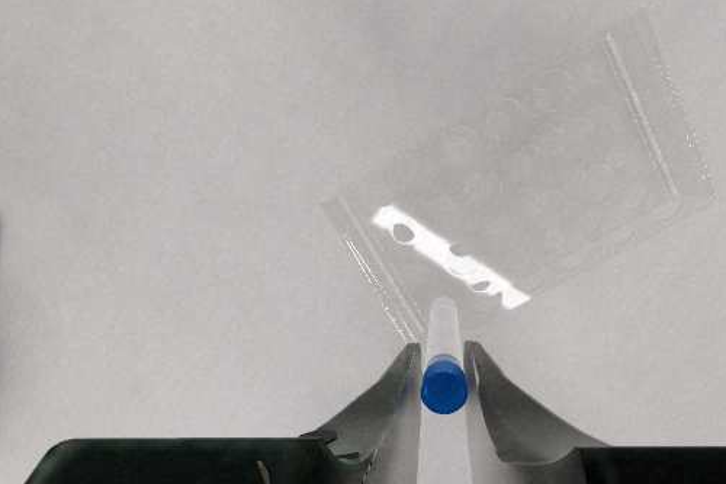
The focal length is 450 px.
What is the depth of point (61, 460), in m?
0.034
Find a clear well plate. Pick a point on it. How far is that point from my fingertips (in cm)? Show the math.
Where the fingertips would meet: at (443, 337), depth ≈ 14.3 cm
Clear well plate: at (506, 198), depth ≈ 16.8 cm
Ahead = object depth - fingertip depth = 16.8 - 14.3 = 2.5 cm
Right of the fingertips ≈ 2.4 cm
Down from the fingertips ≈ -4.9 cm
Straight-line distance = √(ahead² + right² + down²) = √(2.5² + 2.4² + (-4.9)²) = 6.0 cm
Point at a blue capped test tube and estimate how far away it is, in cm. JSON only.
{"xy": [446, 345], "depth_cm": 14.2}
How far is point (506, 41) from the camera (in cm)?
18.6
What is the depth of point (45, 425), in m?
0.243
